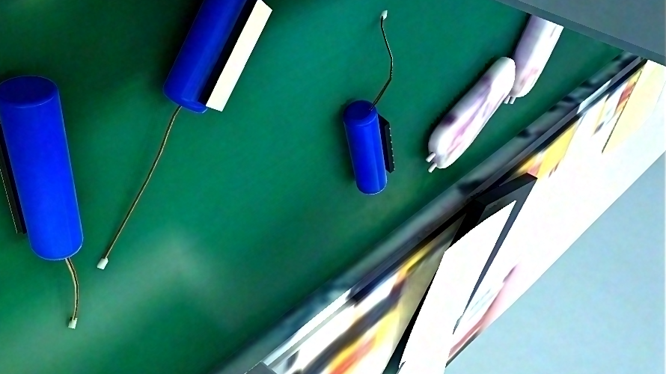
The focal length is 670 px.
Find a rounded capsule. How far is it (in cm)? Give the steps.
Position in the image: (462, 120)
Endpoints: (431, 162), (513, 60)
Size in the image = √((513 − 431)² + (162 − 60)²) = 131 px
Physical size ≈ 9.3 cm
Distance = focal length × physical size / size in the image = 670 × 9.3 / 131 = 47.6 cm
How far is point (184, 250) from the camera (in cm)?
34.1
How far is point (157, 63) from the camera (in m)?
0.264
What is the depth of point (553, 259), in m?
0.909
